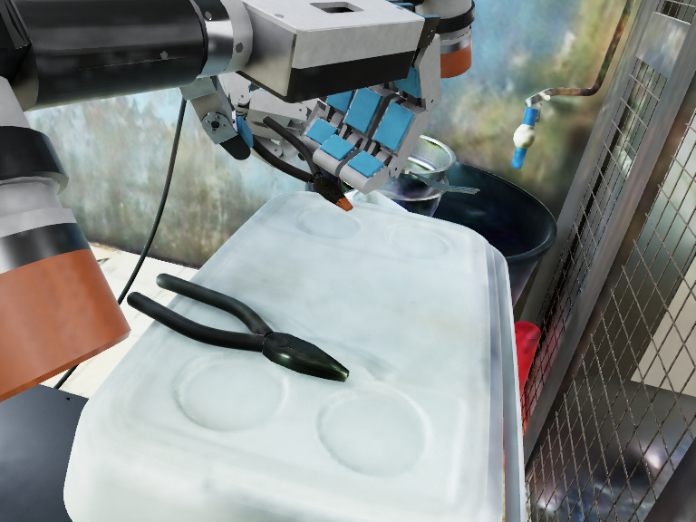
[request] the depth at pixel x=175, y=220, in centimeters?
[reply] 222.0 cm
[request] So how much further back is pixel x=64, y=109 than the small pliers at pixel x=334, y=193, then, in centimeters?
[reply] 166.1 cm
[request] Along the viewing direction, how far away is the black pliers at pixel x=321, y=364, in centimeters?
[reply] 39.5 cm
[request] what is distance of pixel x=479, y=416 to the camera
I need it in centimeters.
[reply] 38.6 cm
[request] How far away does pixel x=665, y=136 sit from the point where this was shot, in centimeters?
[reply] 101.9 cm
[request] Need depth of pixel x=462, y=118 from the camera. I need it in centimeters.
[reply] 178.1 cm
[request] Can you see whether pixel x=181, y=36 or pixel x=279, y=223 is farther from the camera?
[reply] pixel x=279, y=223
